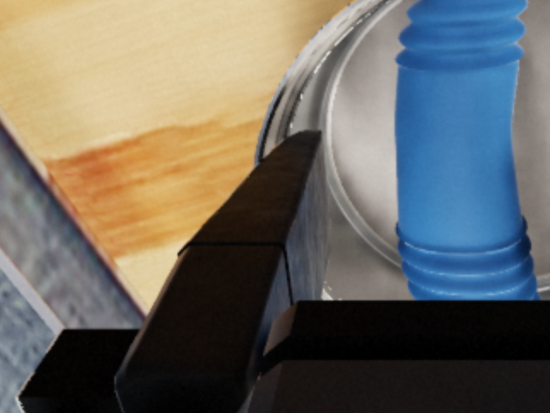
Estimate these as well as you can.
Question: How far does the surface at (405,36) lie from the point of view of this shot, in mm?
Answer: 91 millimetres.

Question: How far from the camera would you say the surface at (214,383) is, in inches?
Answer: 3 inches.

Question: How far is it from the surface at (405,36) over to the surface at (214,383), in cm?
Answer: 6 centimetres.

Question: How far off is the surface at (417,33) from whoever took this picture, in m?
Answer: 0.09 metres.

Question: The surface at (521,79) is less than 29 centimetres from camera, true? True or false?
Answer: True.

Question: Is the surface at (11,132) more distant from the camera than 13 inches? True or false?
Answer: False.

